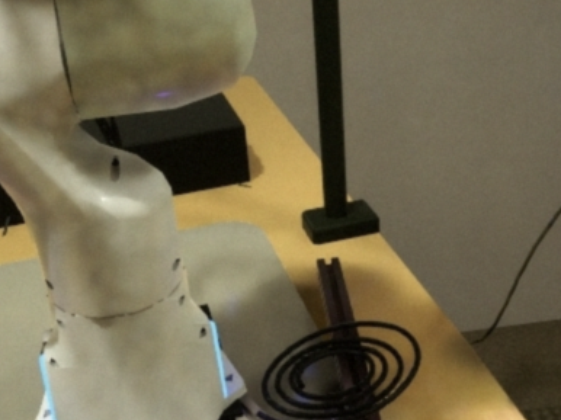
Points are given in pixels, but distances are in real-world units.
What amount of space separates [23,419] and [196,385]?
204 millimetres

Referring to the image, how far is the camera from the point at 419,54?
1704 millimetres

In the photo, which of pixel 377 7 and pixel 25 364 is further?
pixel 377 7

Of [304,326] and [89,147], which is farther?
[304,326]

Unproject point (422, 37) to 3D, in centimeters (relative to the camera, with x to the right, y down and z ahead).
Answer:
(28.3, -34.6, 168.8)

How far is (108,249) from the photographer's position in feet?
1.89

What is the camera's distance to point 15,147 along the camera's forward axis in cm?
53.2

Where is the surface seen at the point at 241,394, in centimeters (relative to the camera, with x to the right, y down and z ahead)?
(-3.4, 16.5, 72.5)

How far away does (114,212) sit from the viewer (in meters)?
0.57

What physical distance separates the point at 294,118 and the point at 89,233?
3.917 ft

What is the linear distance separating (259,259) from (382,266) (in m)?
0.15

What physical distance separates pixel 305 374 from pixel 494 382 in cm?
17.7

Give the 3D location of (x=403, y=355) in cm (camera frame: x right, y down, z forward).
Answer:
(12.2, 14.5, 82.1)

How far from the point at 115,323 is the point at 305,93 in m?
1.17

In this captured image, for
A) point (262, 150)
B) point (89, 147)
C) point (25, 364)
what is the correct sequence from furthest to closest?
point (262, 150) → point (25, 364) → point (89, 147)

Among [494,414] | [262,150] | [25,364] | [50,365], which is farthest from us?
[262,150]

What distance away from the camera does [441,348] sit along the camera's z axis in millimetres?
827

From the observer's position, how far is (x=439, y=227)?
1.90 metres

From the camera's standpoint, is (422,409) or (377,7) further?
(377,7)

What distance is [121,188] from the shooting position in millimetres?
580

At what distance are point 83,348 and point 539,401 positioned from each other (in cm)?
142.1

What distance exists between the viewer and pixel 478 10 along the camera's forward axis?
1678 mm

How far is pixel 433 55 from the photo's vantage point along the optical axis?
1.71 m
